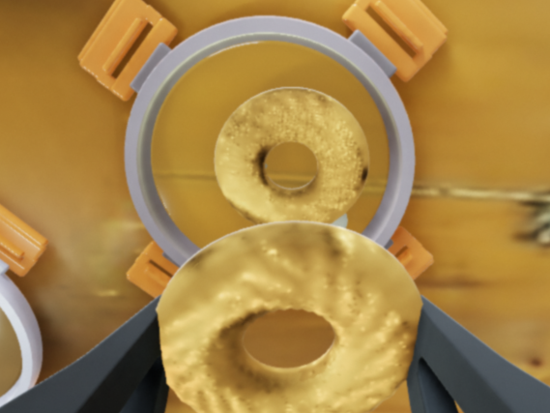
Q: Is it the surface at (393, 322) or the surface at (12, 408) that's farther from the camera? Return JSON.
A: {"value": "surface at (393, 322)"}
Q: For my depth test, please say which of the surface at (322, 132) and the ring biscuits at (373, 362) is the farther object. Return JSON.
A: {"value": "surface at (322, 132)"}
Q: Find the distance between the surface at (164, 322) and the camera. Report lengths in mm. Return JSON.
A: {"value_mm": 97}
Q: Tell me the distance from the viewpoint to the surface at (293, 376). Report lengths in mm. Return JSON.
A: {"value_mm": 108}
